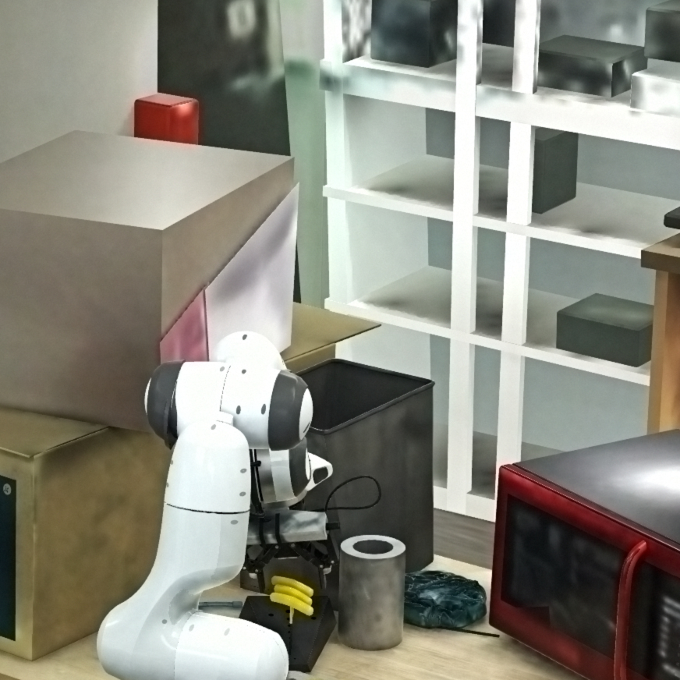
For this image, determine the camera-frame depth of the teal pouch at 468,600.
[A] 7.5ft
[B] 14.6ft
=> [B] 14.6ft
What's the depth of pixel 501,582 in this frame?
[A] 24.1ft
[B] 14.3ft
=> [B] 14.3ft
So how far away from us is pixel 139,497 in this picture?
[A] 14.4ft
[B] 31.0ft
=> [A] 14.4ft
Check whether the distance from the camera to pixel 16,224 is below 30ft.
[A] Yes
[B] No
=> [A] Yes
